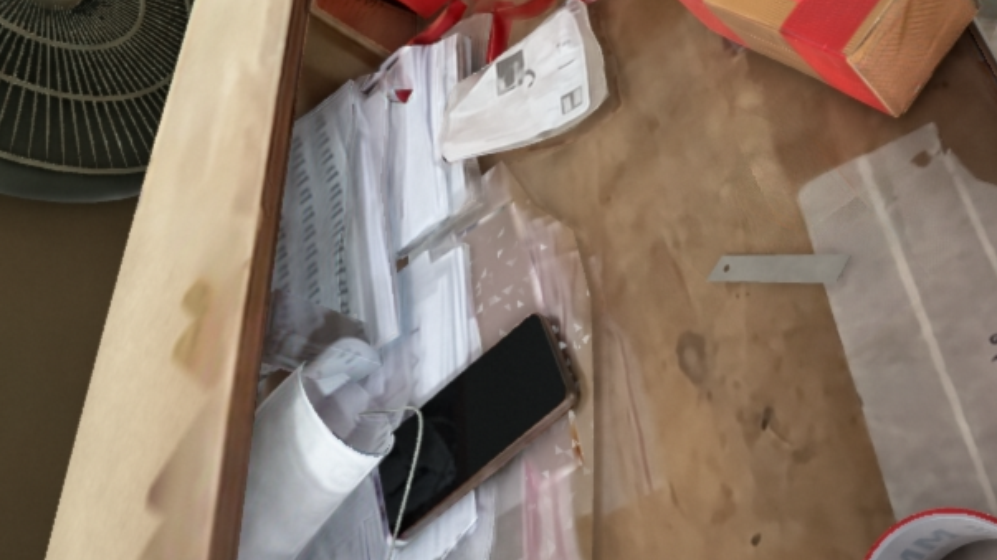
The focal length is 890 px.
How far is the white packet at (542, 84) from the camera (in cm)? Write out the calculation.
Real span ~ 16.0 cm
Opposite edges: (446, 158), (598, 42)
Span in pixels = sqrt((598 - 446)**2 + (158 - 42)**2) = 191 px
Distance = focal length * real span / span in pixels = 890 * 16.0 / 191 = 74.6 cm
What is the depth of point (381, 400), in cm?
69.8
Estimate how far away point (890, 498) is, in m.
0.43
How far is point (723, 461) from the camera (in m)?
0.51
